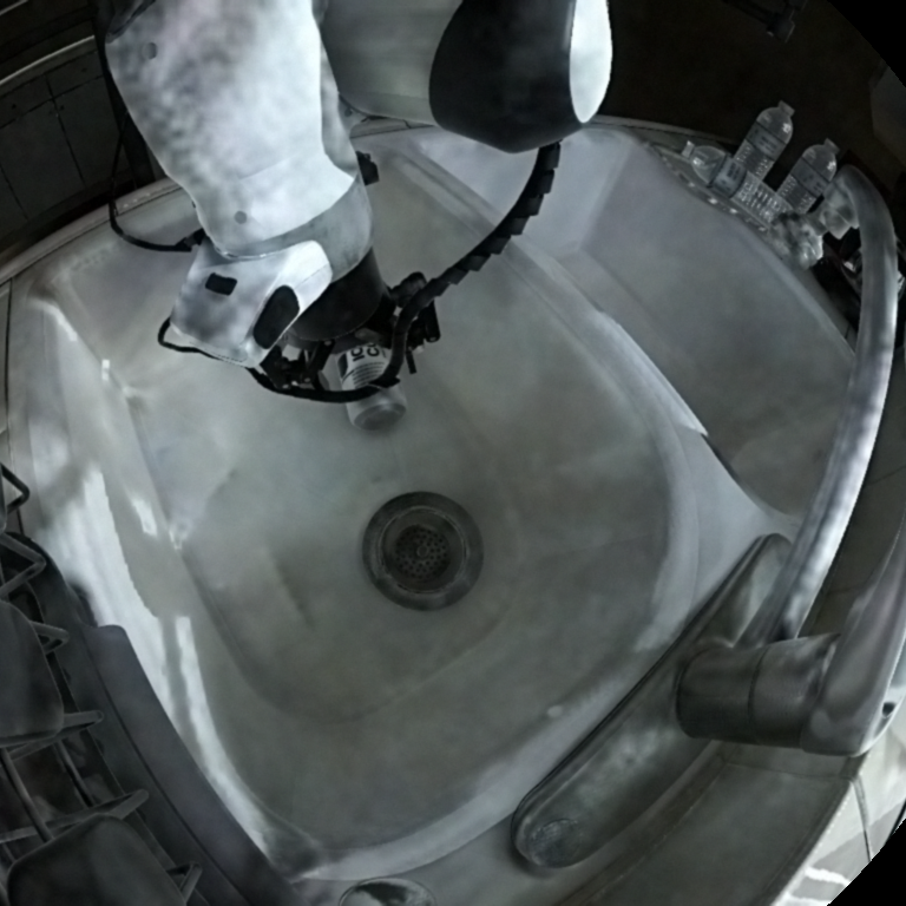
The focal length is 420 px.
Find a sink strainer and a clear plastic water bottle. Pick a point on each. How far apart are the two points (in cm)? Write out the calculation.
Sink strainer: at (419, 558), depth ≈ 40.6 cm
Clear plastic water bottle: at (770, 202), depth ≈ 38.8 cm
Offset in the image plane ≈ 71.1 cm
Depth offset = 40.6 - 38.8 = 1.8 cm
Straight-line distance = √(offset in the image plane² + depth offset²) = √(71.1² + 1.8²) = 71.1 cm
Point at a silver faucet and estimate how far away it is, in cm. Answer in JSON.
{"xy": [722, 701], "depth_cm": 12.3}
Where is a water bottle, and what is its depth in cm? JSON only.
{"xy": [762, 157], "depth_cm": 37.5}
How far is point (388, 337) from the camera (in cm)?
31.1
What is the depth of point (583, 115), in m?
0.126
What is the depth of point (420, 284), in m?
0.289
